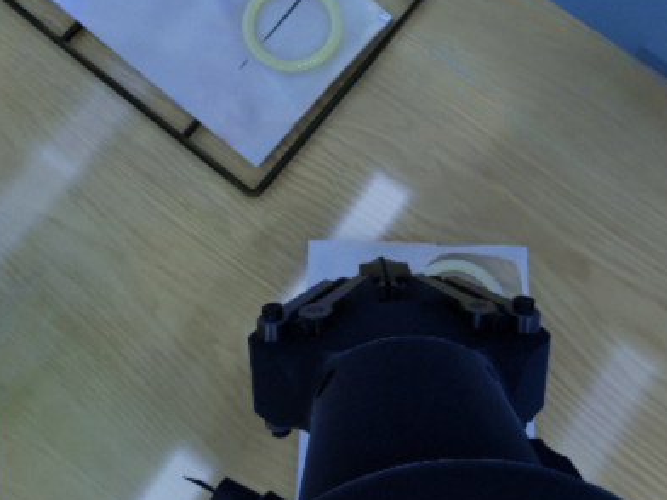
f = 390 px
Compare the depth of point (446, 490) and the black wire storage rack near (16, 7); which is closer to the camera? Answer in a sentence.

Of point (446, 490) and the black wire storage rack near (16, 7), the one in front from the camera's view is point (446, 490).

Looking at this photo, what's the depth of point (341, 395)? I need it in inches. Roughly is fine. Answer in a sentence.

The range from the camera to point (341, 395) is 3 inches.

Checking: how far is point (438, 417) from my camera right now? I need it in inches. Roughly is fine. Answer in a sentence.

Point (438, 417) lies at roughly 3 inches from the camera.

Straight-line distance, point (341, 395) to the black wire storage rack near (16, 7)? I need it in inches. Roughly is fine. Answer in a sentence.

From point (341, 395) to the black wire storage rack near (16, 7) it is 16 inches.

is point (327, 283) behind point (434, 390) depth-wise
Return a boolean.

true

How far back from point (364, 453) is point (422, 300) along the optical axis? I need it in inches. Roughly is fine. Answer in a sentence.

Along the optical axis, point (422, 300) is offset behind point (364, 453) by 3 inches.

